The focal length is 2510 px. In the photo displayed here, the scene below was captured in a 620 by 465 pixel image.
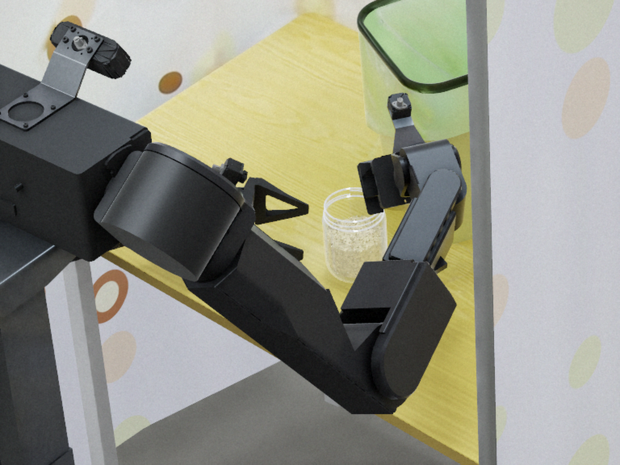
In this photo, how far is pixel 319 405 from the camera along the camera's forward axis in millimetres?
4316

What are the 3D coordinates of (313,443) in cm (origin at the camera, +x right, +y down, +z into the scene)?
(0.6, 35.6, 423.7)

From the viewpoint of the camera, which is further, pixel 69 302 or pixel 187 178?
pixel 69 302

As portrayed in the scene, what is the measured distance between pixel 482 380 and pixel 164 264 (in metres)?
0.37

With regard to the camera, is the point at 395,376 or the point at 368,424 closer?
the point at 395,376

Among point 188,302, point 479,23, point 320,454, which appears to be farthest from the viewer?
point 320,454

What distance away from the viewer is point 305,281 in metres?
2.79

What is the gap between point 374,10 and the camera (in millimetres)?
3403

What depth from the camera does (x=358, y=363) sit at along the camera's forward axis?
2856 mm

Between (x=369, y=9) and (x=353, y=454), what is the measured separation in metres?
1.06

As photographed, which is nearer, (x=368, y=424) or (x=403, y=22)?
(x=403, y=22)

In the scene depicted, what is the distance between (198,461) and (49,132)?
1.58 meters

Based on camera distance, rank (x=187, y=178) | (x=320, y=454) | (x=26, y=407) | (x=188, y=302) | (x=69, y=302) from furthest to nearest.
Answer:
(x=320, y=454) > (x=69, y=302) > (x=188, y=302) > (x=26, y=407) > (x=187, y=178)

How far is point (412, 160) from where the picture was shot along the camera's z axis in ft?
10.07

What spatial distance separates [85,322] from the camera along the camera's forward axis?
369.6 centimetres

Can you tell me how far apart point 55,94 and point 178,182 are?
0.740 feet

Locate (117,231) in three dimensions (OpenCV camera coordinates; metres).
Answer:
(-0.204, -0.001, 2.661)

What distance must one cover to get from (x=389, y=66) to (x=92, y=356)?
2.421 ft

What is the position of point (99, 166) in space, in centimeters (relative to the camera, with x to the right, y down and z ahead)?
(-22.4, -7.0, 267.3)

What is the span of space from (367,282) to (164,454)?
1.35 metres

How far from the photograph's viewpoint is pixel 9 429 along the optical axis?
2.84m

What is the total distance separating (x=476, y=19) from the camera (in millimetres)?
2321

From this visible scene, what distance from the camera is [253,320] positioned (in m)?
2.76
